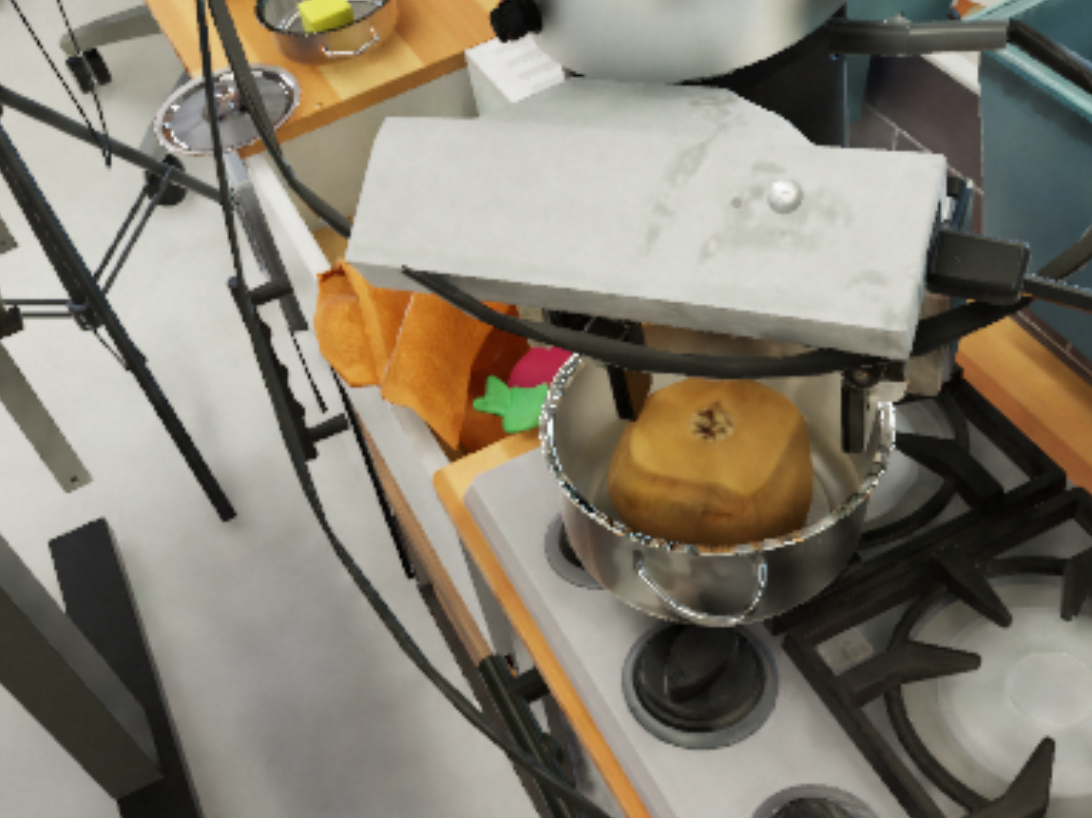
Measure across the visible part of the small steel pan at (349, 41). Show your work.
True size: about 9.9 cm
Edge pixels: (253, 7), (395, 7)
Apparent size = 395 - 253 = 142 px
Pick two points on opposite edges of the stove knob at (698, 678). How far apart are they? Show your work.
True size: about 5.0 cm
Edge pixels: (633, 671), (764, 686)
Apparent size = sqrt((764 - 633)^2 + (686 - 671)^2) = 132 px
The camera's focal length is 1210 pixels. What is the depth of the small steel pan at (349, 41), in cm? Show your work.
Depth = focal length * true size / apparent size = 1210 * 9.9 / 142 = 84.4 cm
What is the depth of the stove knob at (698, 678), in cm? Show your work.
Depth = focal length * true size / apparent size = 1210 * 5.0 / 132 = 45.8 cm
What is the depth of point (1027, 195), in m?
0.472
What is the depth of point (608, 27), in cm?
28.0
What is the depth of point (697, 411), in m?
0.457
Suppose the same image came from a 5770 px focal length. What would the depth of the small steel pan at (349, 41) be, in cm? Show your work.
Depth = focal length * true size / apparent size = 5770 * 9.9 / 142 = 402.3 cm
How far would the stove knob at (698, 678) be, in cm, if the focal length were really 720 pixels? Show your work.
Depth = focal length * true size / apparent size = 720 * 5.0 / 132 = 27.3 cm
